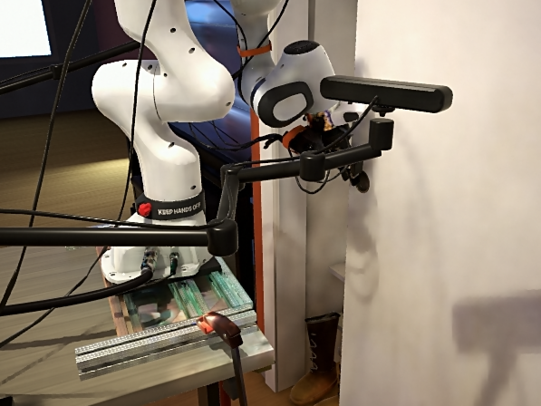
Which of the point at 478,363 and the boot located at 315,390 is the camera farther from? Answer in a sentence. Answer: The boot located at 315,390 lies farther out.
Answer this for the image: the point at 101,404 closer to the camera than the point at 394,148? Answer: yep
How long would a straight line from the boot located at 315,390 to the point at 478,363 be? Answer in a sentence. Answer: It's about 0.90 meters.
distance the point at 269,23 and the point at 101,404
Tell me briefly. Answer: Somewhere around 1.00 meters.
